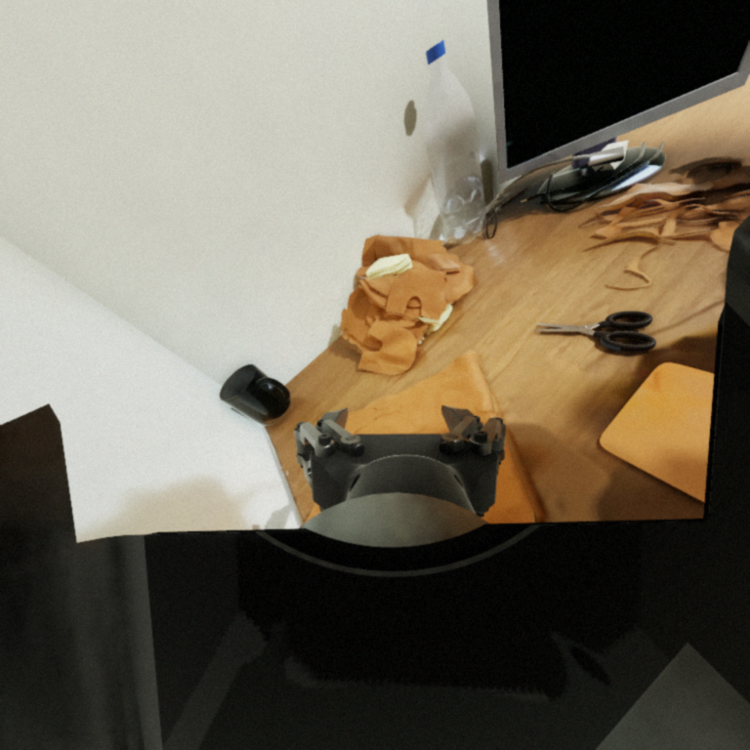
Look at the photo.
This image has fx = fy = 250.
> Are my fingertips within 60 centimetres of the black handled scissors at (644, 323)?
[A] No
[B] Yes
[B]
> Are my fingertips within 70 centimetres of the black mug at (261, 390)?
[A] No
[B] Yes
[B]
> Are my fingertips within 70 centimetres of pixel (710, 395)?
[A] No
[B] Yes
[B]
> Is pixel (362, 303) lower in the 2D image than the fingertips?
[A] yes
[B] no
[B]
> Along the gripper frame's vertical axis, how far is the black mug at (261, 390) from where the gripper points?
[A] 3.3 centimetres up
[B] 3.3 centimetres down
[B]
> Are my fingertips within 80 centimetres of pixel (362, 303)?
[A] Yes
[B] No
[A]
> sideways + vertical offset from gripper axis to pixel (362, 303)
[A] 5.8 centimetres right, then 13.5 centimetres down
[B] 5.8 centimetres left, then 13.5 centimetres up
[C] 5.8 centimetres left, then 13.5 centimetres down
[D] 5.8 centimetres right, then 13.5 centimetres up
[B]
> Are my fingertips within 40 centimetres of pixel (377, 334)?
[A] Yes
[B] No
[A]
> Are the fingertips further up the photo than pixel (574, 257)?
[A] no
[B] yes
[A]
